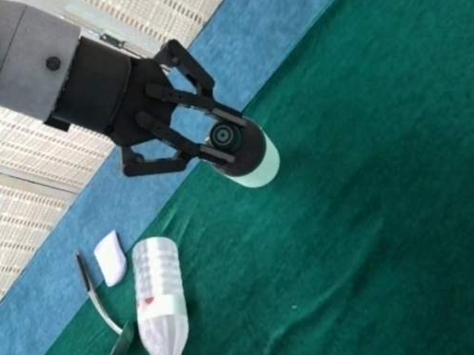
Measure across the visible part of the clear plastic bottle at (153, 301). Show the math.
True size ~ 6.7 cm
Edges: (136, 304), (184, 298)
Size in the image = sqrt((184 - 136)**2 + (304 - 298)**2) = 48 px
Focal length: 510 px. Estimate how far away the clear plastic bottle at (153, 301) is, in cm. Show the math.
Depth = focal length * true size / size in the image = 510 * 6.7 / 48 = 71.2 cm
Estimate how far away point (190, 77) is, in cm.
48.9
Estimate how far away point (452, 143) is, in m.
0.524
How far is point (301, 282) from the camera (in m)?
0.605
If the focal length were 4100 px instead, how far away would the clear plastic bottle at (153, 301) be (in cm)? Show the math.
Depth = focal length * true size / size in the image = 4100 * 6.7 / 48 = 572.3 cm
